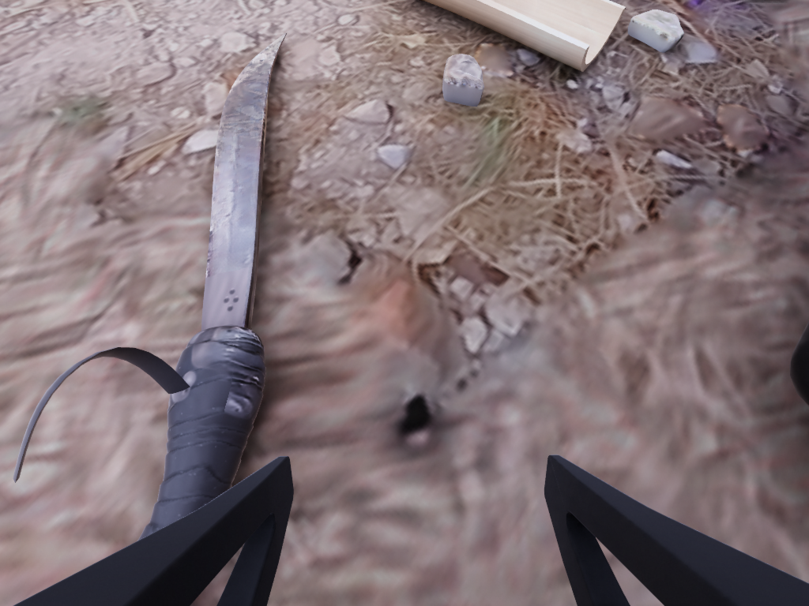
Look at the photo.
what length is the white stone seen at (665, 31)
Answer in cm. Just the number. 4.4
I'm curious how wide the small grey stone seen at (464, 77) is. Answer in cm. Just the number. 3.2
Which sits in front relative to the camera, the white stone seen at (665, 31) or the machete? machete
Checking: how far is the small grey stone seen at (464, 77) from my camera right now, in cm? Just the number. 29.2
